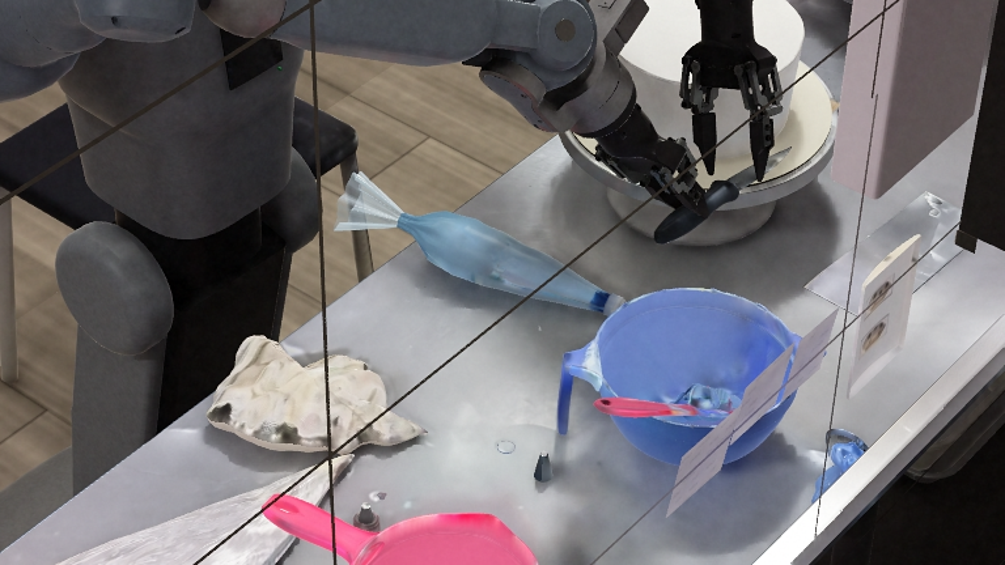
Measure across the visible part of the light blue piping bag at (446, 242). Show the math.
Real span ≈ 5.8 cm
Opposite edges: (437, 266), (458, 214)
Span in the image = √((458 − 437)² + (266 − 214)²) = 56 px
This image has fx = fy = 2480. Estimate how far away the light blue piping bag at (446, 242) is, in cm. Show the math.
Depth = focal length × real span / span in the image = 2480 × 5.8 / 56 = 256.9 cm
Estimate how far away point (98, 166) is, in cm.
248.0
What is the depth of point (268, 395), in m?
2.375
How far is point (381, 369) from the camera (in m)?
2.459
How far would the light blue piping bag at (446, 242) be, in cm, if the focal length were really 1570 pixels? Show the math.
Depth = focal length × real span / span in the image = 1570 × 5.8 / 56 = 162.6 cm
